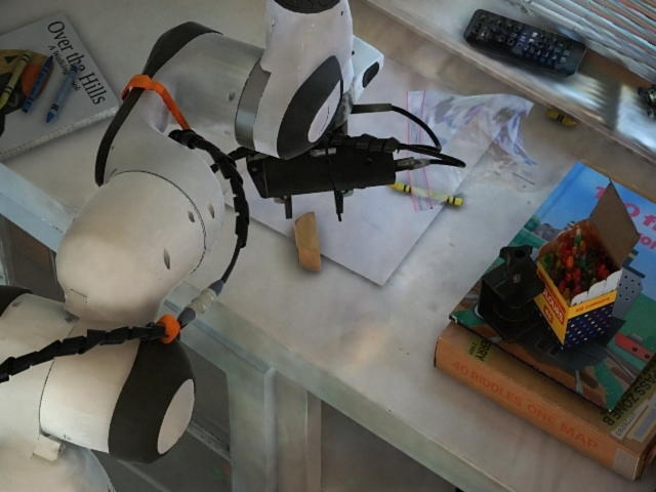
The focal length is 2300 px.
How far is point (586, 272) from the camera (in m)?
2.349
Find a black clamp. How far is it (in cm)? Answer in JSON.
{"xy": [503, 283], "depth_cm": 237.2}
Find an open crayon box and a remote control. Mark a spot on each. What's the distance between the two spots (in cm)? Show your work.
Open crayon box: at (558, 317), depth ≈ 238.4 cm
Remote control: at (540, 52), depth ≈ 261.0 cm
Offset in the image plane ≈ 29.3 cm
Depth offset = 261.0 − 238.4 = 22.6 cm
Distance = √(offset in the image plane² + depth offset²) = √(29.3² + 22.6²) = 37.0 cm
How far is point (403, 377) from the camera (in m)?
2.466
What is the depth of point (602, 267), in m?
2.334
